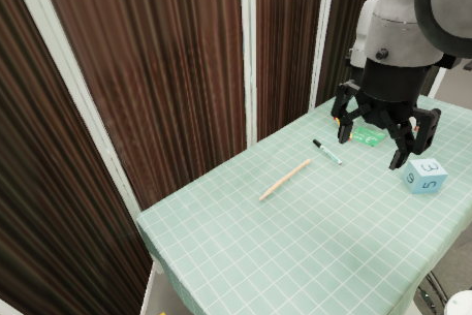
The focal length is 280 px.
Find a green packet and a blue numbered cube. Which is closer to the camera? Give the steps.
Green packet: pixel (364, 137), depth: about 97.4 cm
Blue numbered cube: pixel (421, 181), depth: about 74.9 cm
Compare the depths: 74.9 < 97.4
Answer: blue numbered cube
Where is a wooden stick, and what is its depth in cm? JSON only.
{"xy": [274, 186], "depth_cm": 83.1}
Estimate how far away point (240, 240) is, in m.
0.724
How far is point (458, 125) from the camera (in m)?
0.994
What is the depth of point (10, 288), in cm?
58.1
